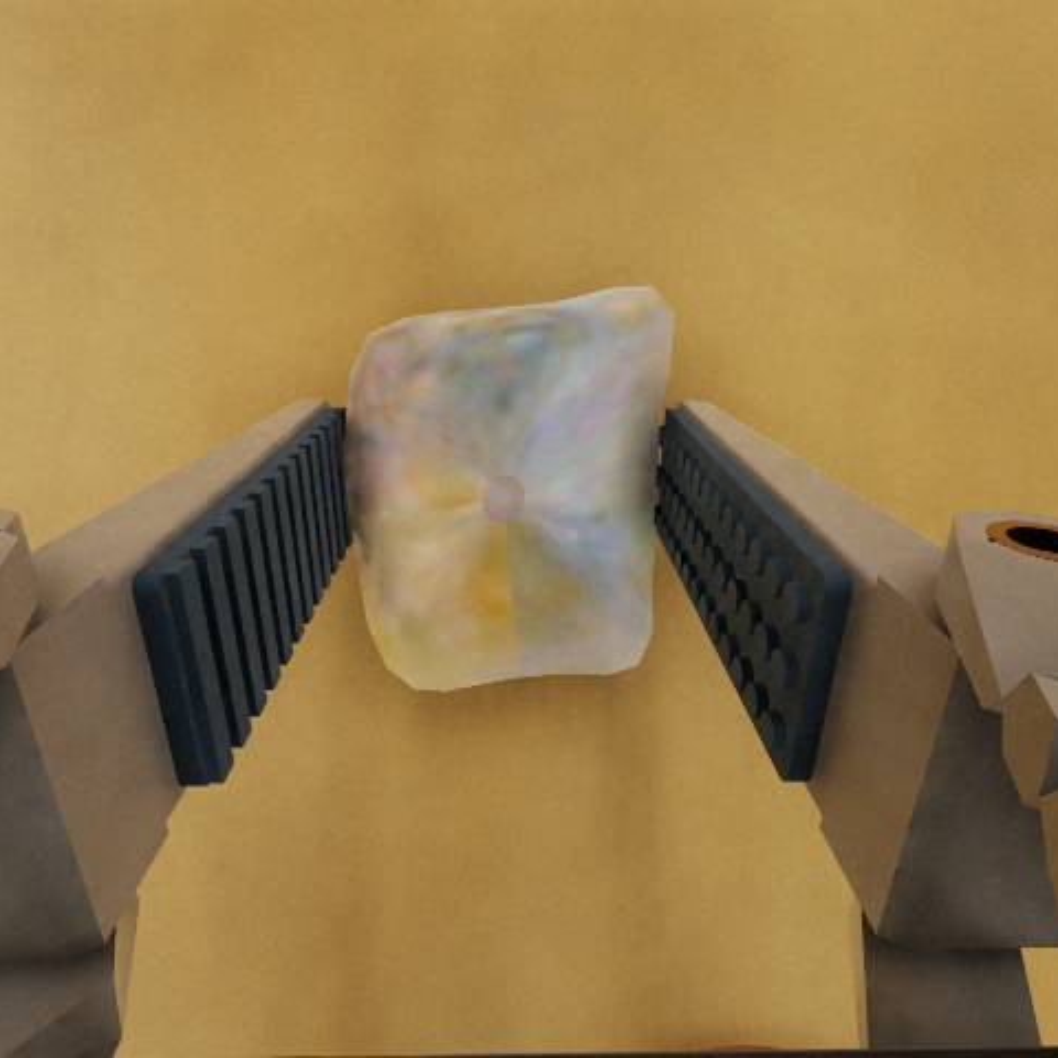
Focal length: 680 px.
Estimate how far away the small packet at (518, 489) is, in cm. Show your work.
Physical span ≈ 5.2 cm
Edges: (499, 308), (538, 673)
Apparent span = √((538 - 499)² + (673 - 308)²) = 367 px
Distance from the camera = focal length × physical span / apparent span = 680 × 5.2 / 367 = 9.6 cm
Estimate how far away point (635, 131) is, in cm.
14.5
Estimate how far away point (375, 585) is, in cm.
9.8
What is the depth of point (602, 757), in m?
0.14
